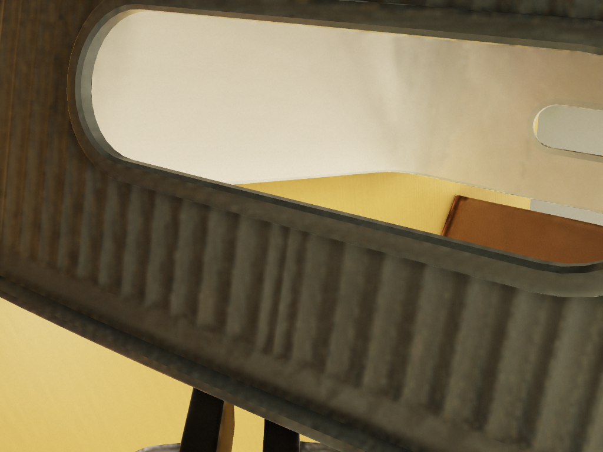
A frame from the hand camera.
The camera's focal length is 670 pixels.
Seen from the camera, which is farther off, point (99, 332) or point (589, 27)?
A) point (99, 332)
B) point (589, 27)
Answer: A
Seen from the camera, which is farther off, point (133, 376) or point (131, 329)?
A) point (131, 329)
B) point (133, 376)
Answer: B
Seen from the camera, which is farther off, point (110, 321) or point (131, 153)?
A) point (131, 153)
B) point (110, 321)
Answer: A
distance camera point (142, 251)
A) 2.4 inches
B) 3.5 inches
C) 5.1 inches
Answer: C
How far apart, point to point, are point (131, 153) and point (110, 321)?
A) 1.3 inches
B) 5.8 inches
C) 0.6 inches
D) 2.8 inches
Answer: B
